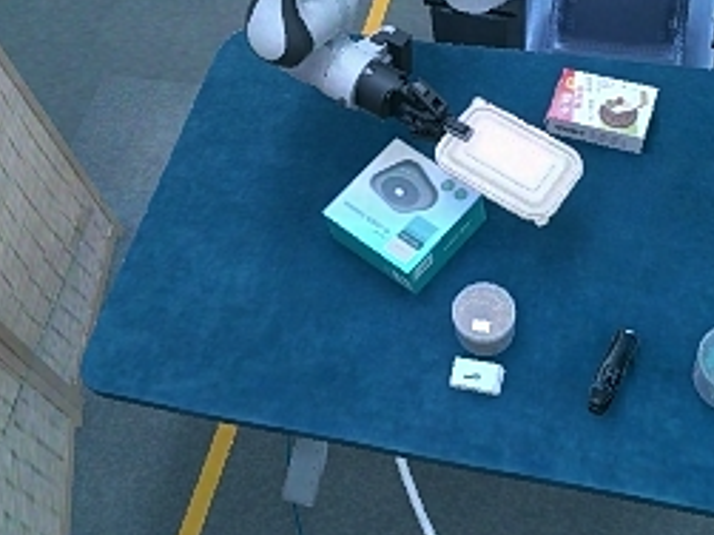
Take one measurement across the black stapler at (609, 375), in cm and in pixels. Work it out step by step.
Physical span: about 12.2 cm
Edges: (591, 412), (632, 330)
Span in pixels = sqrt((632 - 591)^2 + (412 - 330)^2) = 92 px
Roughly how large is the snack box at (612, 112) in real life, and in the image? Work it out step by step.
Physical span: about 15.1 cm
Edges: (552, 98), (648, 121)
Span in pixels = sqrt((648 - 552)^2 + (121 - 98)^2) = 99 px
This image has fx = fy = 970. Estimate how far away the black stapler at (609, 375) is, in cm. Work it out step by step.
Depth = focal length * physical span / span in pixels = 970 * 12.2 / 92 = 128.6 cm
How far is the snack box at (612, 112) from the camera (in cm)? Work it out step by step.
Depth = focal length * physical span / span in pixels = 970 * 15.1 / 99 = 147.9 cm
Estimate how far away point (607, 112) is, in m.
1.506
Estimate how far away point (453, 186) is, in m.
1.417
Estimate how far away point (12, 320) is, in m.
1.881
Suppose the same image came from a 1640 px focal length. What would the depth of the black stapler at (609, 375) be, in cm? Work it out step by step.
Depth = focal length * physical span / span in pixels = 1640 * 12.2 / 92 = 217.5 cm
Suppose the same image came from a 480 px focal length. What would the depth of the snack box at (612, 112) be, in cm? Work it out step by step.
Depth = focal length * physical span / span in pixels = 480 * 15.1 / 99 = 73.2 cm
